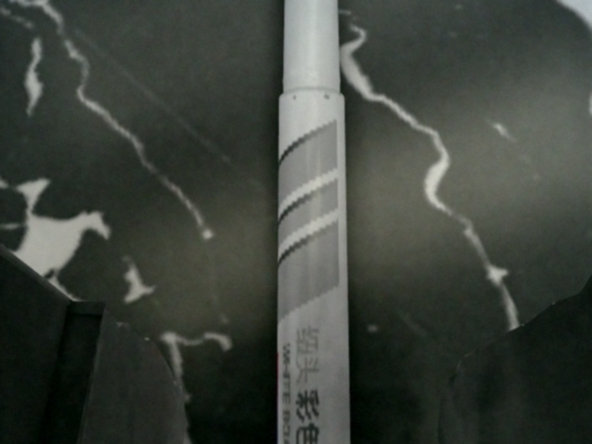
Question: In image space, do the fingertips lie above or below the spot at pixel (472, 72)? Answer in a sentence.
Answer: The fingertips appear below the spot at pixel (472, 72) in the image.

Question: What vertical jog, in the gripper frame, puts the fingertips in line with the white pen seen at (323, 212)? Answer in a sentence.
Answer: The up/down offset of the white pen seen at (323, 212) from the tool axis, in the end effector's frame, is 10 millimeters up.

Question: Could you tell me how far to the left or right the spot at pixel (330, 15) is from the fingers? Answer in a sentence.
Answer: The arm's lateral step to align the jaws with the spot at pixel (330, 15) is 2 millimeters to the right.

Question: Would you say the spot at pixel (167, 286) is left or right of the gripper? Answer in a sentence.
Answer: With the gripper as reference, the spot at pixel (167, 286) sits to the left.

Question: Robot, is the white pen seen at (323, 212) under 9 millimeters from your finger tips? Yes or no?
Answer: no

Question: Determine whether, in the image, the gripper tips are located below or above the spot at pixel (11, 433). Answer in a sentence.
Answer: In the image, the gripper tips are above the spot at pixel (11, 433).

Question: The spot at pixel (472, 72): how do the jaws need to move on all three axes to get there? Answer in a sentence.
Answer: Using the gripper's own axes, the move from the fingertips to the spot at pixel (472, 72) is 25 millimeters to the right, 26 millimeters up and 39 millimeters forward.

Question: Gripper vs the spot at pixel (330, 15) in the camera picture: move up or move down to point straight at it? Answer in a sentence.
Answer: From the wrist cam's viewpoint, getting the tool on the spot at pixel (330, 15) means going up.

